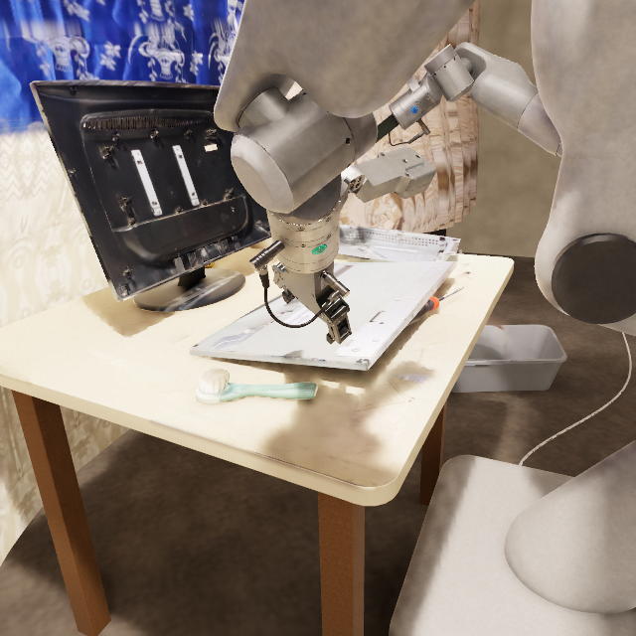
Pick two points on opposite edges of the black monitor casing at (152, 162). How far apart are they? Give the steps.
Real size ≈ 38.0 cm
Edge pixels: (122, 80), (207, 306)
Apparent size = sqrt((207 - 122)^2 + (306 - 80)^2) = 241 px
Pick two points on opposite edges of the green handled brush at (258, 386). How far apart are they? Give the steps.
Real size ≈ 13.8 cm
Edge pixels: (198, 386), (317, 386)
Apparent size = 317 - 198 = 119 px
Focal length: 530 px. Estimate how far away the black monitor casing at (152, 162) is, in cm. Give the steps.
Distance from the camera = focal length * real size / apparent size = 530 * 38.0 / 241 = 83.6 cm
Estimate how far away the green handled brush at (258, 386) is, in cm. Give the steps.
Distance from the camera = focal length * real size / apparent size = 530 * 13.8 / 119 = 61.5 cm
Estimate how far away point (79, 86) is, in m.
0.75
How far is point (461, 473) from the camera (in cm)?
100.9
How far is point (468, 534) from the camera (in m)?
0.87
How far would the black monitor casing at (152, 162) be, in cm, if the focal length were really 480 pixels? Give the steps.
Distance from the camera = focal length * real size / apparent size = 480 * 38.0 / 241 = 75.7 cm
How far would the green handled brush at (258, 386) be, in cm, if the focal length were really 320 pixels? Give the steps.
Distance from the camera = focal length * real size / apparent size = 320 * 13.8 / 119 = 37.1 cm
